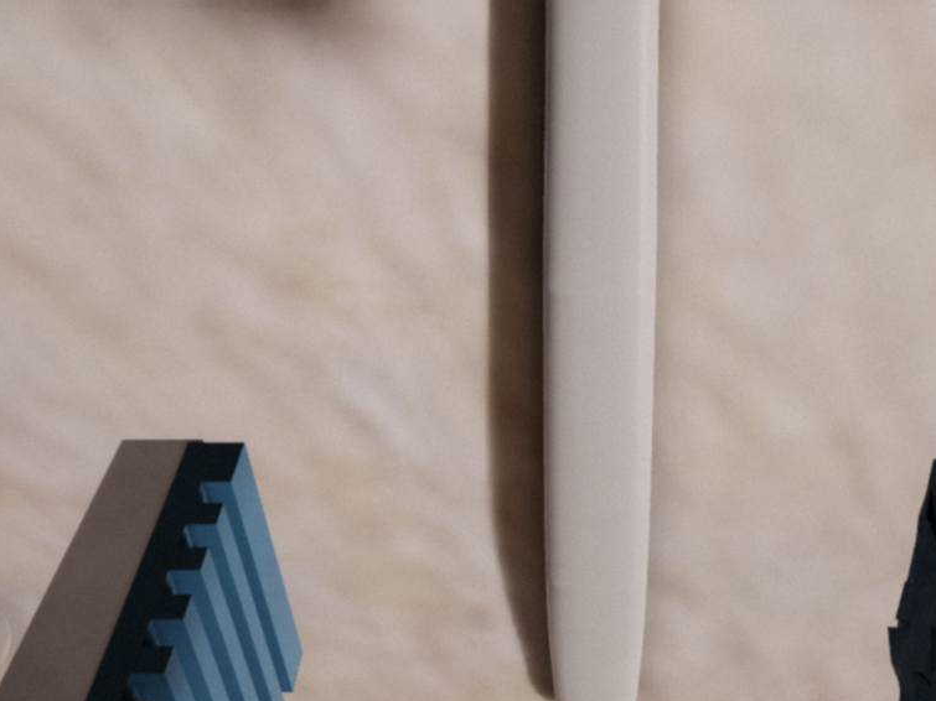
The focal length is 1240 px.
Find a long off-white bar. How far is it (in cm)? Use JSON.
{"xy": [610, 78], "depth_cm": 11.9}
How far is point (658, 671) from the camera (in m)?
0.19
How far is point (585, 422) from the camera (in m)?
0.15
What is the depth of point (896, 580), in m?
0.18
